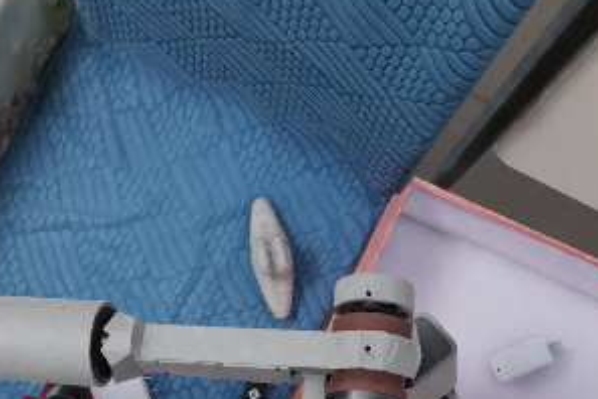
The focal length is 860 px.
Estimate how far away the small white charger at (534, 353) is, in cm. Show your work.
Real span ≈ 6.6 cm
Edge pixels: (495, 371), (561, 342)
Span in the image = √((561 - 495)² + (371 - 342)²) = 72 px
Distance = focal length × real span / span in the image = 860 × 6.6 / 72 = 78.8 cm
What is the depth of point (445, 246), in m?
0.855
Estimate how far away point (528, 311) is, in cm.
84.7
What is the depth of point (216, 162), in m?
0.875
